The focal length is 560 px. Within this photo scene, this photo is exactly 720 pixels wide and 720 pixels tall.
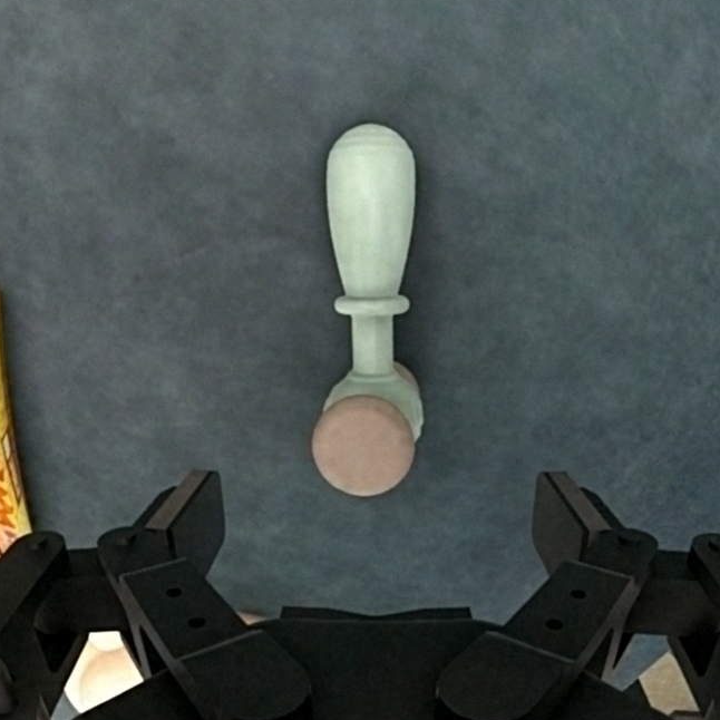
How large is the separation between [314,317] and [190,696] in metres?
0.183

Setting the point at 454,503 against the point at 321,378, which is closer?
the point at 321,378

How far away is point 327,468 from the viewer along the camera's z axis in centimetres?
17.8

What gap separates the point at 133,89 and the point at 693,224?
0.248 m

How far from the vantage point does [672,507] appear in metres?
0.288

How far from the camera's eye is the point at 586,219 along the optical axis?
0.714 feet

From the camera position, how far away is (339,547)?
0.287 metres

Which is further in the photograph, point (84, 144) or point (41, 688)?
point (84, 144)

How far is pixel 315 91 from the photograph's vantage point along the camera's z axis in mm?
195

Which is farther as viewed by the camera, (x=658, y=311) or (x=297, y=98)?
(x=658, y=311)

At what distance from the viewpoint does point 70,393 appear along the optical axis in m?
0.245

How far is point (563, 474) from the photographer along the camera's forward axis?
136 mm

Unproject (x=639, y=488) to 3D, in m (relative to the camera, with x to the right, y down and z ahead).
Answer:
(0.155, 0.073, 0.280)

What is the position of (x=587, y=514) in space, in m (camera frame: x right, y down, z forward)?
(0.050, 0.034, 0.113)

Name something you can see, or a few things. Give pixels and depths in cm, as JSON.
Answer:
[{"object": "light green toy hammer", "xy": [372, 397], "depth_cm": 17.6}]

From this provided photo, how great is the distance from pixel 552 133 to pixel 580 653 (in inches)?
7.76

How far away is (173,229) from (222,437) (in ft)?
0.324

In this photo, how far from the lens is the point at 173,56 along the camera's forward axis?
186mm
